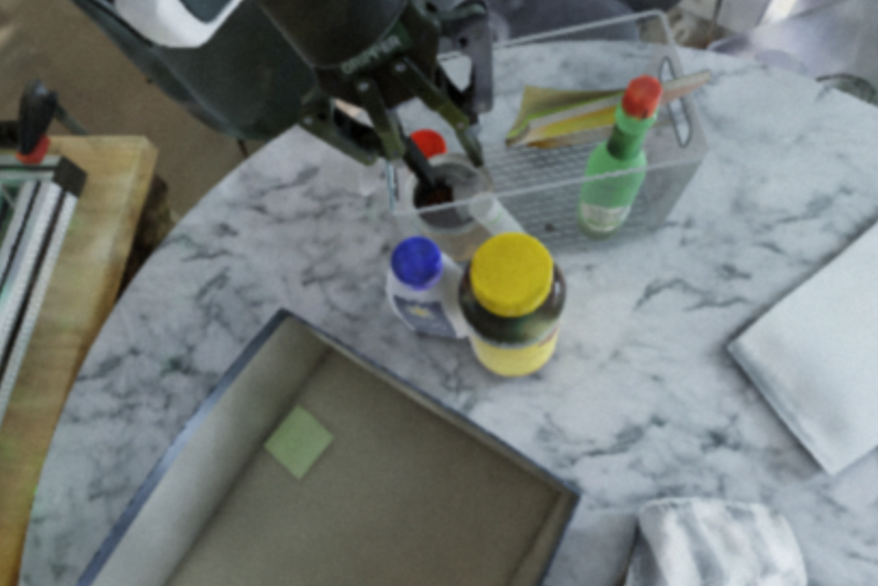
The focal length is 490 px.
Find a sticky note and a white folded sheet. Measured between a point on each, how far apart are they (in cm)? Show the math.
Sticky note: at (300, 453), depth ≈ 46.9 cm
White folded sheet: at (827, 360), depth ≈ 42.7 cm
Difference in the image plane ≈ 48.1 cm
Depth difference = 46.9 - 42.7 = 4.2 cm
Distance = √(difference in the image plane² + depth difference²) = √(48.1² + 4.2²) = 48.3 cm
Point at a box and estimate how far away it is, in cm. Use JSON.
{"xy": [334, 543], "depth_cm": 44.5}
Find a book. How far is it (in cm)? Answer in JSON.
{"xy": [545, 115], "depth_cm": 36.9}
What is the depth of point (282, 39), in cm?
103.4
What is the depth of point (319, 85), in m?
0.30
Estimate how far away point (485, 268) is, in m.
0.33
